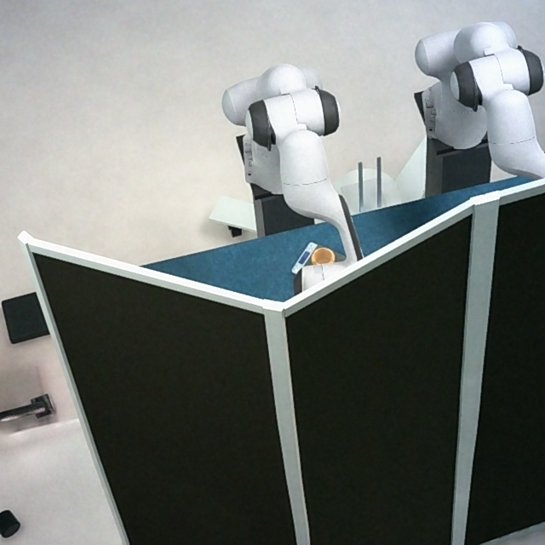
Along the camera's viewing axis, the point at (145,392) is 373 cm out.
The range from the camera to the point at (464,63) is 404 cm.
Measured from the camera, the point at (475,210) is 333 cm away.
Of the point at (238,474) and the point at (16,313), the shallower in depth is the point at (238,474).
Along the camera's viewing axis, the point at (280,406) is 356 cm out.
